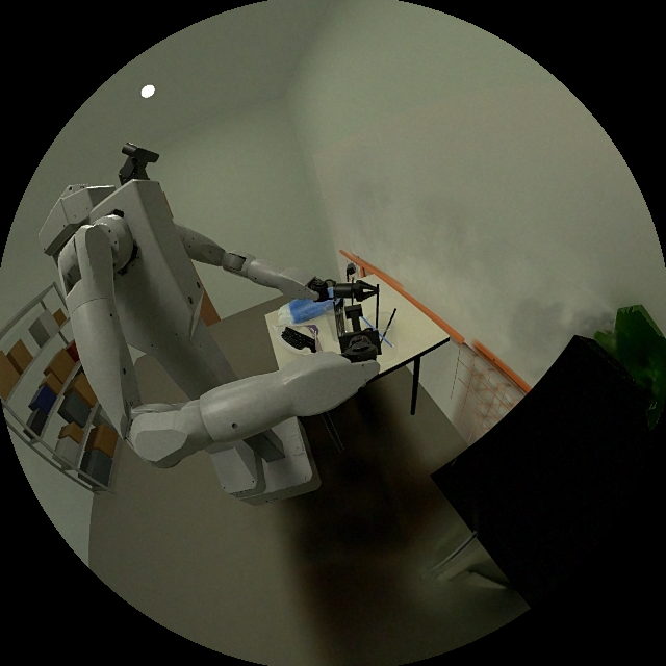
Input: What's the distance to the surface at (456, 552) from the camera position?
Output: roughly 69.6 cm
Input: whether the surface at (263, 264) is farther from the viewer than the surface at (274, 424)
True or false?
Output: true
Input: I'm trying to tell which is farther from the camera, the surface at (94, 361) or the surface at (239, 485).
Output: the surface at (239, 485)
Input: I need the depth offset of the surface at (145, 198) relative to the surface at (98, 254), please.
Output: roughly 10.1 cm
